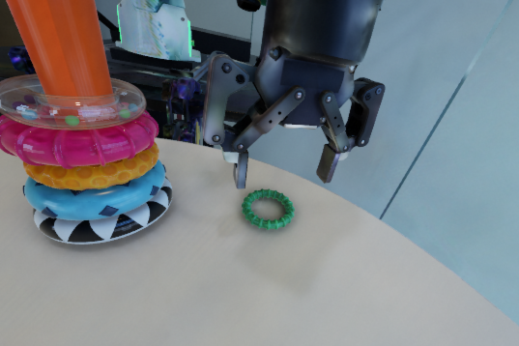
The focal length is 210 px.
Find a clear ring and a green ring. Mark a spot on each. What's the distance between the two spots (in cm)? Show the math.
Clear ring: pixel (23, 103), depth ≈ 12.5 cm
Green ring: pixel (279, 222), depth ≈ 23.3 cm
Gap in the image plane ≈ 17.6 cm
Depth gap = 23.3 - 12.5 = 10.8 cm
Distance = √(gap in the image plane² + depth gap²) = √(17.6² + 10.8²) = 20.6 cm
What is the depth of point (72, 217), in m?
0.16
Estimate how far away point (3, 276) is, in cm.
15.2
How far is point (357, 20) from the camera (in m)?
0.12
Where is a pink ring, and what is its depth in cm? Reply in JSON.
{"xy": [10, 137], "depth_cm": 13.4}
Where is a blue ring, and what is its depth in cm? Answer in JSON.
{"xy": [107, 205], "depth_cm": 16.6}
